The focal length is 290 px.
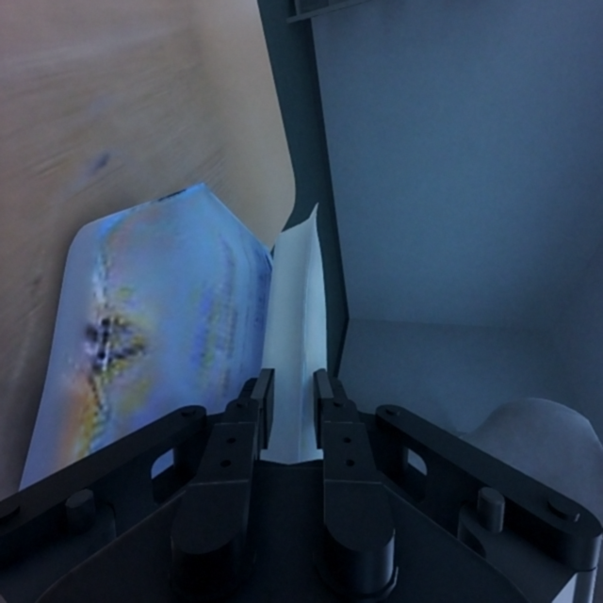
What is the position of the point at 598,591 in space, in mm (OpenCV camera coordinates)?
(242, 235, 238)

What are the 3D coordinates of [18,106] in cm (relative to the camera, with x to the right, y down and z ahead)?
(-13.8, -9.5, 14.3)

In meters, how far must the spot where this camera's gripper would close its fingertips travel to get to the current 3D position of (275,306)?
0.045

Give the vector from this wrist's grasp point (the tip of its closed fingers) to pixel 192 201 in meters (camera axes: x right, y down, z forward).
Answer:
(-0.053, -0.098, 0.006)

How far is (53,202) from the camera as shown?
0.521 ft

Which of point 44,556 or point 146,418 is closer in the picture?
point 44,556

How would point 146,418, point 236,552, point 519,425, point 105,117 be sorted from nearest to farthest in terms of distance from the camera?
point 236,552
point 146,418
point 105,117
point 519,425

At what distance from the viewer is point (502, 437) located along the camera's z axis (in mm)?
320

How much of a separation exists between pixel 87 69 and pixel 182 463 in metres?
0.222

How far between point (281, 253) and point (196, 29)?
250 millimetres

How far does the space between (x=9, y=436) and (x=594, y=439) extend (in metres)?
0.480

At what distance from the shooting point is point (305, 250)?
0.154m

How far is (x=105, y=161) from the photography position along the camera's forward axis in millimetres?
185

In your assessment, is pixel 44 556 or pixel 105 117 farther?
pixel 105 117

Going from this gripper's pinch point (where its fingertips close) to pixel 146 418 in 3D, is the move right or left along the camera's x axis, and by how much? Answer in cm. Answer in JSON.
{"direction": "left", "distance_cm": 6.6}

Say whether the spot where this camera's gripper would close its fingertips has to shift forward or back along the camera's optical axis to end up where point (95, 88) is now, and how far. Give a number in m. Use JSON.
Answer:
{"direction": "forward", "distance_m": 0.030}

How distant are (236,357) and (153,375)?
0.128 feet

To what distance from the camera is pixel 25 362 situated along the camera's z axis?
5.90 inches

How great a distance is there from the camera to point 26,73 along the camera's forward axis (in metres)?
0.146

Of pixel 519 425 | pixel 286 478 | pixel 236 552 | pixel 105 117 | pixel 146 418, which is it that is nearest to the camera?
pixel 236 552

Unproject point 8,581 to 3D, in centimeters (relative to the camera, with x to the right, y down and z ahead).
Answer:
(-5.5, 5.3, 5.5)

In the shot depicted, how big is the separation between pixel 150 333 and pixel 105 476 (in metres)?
0.075

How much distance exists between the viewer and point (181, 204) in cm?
15.2

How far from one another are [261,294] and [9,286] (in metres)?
0.123

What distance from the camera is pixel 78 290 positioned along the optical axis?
149 mm

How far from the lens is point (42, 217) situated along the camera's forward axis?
15.4 centimetres

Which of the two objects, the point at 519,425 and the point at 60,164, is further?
the point at 519,425
